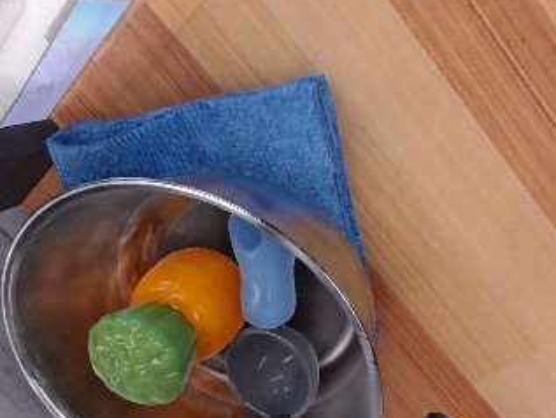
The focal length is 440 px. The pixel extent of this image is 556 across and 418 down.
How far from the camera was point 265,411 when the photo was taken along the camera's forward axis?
0.541ft

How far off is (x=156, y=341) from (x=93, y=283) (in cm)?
4.9

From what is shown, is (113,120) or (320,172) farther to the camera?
(113,120)

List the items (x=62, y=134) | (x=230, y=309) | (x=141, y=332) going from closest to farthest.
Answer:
(x=141, y=332) < (x=230, y=309) < (x=62, y=134)

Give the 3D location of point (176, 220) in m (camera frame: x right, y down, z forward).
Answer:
(-0.037, 0.004, 0.173)

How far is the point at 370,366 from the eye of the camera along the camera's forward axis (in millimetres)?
107

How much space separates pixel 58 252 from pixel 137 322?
35 millimetres

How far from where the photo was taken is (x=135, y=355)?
0.134 m

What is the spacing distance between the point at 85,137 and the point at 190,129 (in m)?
0.047

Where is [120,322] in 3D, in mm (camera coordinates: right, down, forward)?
(-44, 32, 136)

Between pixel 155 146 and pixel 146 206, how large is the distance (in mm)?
21

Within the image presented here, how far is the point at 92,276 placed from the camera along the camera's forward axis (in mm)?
168

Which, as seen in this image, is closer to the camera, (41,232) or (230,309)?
(41,232)

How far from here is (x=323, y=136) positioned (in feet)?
0.466

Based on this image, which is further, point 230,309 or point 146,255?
point 146,255

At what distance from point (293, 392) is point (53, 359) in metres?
0.081

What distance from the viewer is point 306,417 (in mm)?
164

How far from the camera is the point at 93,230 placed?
6.12 inches

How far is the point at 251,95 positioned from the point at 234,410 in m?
0.121

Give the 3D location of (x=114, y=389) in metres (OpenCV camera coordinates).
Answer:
(-0.049, 0.055, 0.145)

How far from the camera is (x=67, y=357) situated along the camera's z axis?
164mm

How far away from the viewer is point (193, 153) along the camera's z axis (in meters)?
0.160

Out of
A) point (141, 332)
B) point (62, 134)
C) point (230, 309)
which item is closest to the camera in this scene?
point (141, 332)
